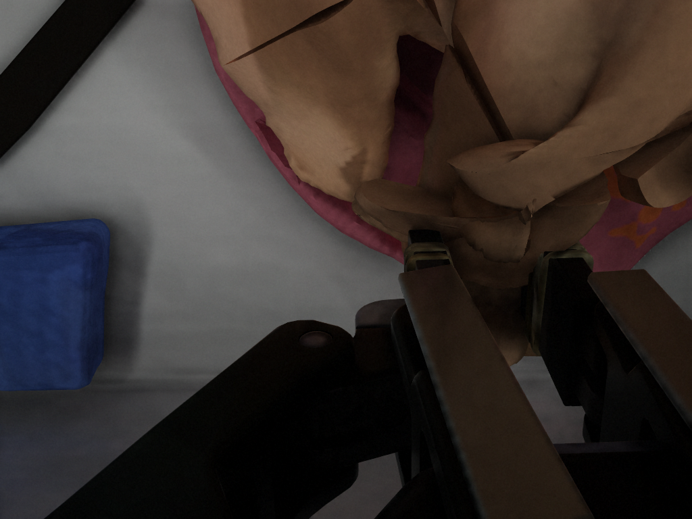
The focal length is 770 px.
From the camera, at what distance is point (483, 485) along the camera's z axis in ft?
0.258

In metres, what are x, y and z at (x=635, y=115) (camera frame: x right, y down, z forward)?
(0.051, -0.025, 0.134)

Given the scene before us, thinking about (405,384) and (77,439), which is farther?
(77,439)

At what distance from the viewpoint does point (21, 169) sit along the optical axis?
23.5cm

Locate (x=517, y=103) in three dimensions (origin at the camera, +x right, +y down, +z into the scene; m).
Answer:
(0.033, -0.030, 0.146)

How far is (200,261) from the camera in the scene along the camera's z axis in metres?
0.247

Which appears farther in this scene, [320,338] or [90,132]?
[90,132]

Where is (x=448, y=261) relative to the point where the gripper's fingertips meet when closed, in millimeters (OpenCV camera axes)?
(-10, -2, -21)

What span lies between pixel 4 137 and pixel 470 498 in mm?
194

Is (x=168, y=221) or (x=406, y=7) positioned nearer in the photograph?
(x=406, y=7)

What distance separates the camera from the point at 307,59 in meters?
0.161

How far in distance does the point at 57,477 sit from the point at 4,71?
0.118 meters

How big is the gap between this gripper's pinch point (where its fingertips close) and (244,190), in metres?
0.094

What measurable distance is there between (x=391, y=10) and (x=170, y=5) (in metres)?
0.088

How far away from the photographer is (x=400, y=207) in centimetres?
16.5

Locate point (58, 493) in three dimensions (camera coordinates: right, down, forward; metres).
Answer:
(-0.082, 0.067, 0.218)

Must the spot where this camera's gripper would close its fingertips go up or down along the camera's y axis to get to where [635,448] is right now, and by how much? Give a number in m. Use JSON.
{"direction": "down", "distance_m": 0.021}

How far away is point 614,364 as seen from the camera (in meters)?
0.114

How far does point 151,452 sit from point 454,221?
0.085 metres

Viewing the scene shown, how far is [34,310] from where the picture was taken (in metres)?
0.228

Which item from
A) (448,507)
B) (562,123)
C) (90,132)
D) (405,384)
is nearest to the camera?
(448,507)

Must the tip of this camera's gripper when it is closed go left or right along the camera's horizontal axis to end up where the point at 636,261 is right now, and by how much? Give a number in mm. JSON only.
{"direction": "right", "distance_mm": 57}

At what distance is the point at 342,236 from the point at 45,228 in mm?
90

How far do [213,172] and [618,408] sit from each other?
0.154 meters

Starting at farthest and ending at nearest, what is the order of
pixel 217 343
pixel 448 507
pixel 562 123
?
pixel 217 343
pixel 562 123
pixel 448 507

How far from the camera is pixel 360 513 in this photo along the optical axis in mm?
207

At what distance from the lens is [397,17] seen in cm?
15.3
